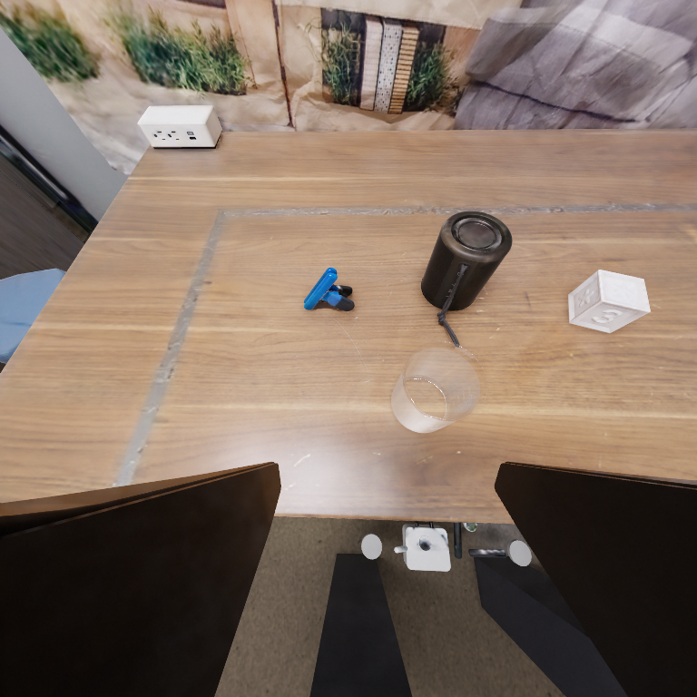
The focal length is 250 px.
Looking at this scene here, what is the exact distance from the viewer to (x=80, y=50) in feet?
1.535

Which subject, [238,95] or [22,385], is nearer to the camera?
[22,385]

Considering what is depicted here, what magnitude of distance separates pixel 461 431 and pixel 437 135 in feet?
2.075

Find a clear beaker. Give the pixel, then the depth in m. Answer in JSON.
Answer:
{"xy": [439, 368], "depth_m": 0.284}

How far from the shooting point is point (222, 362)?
1.101 ft

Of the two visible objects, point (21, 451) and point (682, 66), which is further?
point (682, 66)

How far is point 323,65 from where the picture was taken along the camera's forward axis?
475 millimetres

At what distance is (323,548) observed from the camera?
37.35 inches

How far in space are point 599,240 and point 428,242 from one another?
0.923ft

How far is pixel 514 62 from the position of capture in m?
0.486

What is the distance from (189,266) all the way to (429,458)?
1.470 feet

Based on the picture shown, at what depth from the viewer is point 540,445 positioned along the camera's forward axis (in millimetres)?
286

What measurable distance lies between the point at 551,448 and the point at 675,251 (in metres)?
0.418

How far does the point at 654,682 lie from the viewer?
0.043 metres

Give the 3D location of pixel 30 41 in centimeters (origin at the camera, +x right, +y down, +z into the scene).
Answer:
(-57.1, -55.2, 45.7)

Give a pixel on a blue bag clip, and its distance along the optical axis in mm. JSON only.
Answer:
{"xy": [334, 294], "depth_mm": 340}

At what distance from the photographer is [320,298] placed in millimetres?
344

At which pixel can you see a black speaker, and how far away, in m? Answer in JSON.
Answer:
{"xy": [470, 254], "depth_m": 0.275}

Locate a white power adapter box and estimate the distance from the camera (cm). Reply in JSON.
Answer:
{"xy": [164, 130], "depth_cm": 52.2}

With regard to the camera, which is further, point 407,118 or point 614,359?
point 407,118

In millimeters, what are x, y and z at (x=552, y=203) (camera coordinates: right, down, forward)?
(369, -262, 461)
